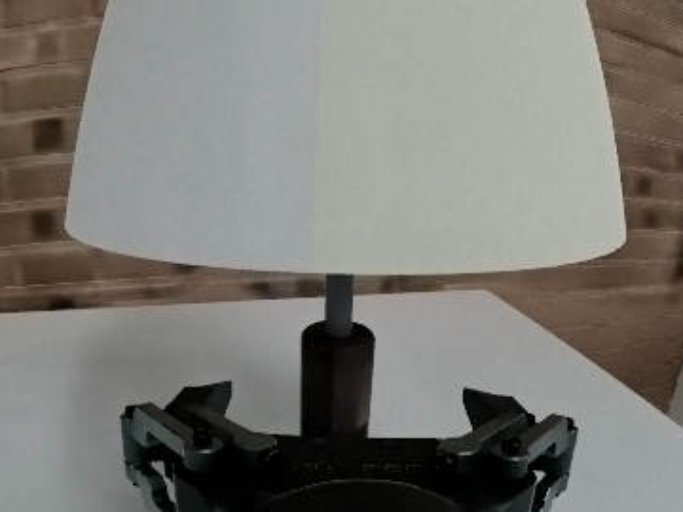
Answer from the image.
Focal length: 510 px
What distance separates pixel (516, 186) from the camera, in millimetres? 110 millimetres
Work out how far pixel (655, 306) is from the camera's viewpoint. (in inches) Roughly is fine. 37 inches
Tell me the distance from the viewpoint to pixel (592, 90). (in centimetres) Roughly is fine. 13 centimetres
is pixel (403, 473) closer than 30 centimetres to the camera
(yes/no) yes
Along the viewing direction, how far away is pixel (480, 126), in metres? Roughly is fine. 0.11 metres
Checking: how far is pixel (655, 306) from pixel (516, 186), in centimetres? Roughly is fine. 106 centimetres
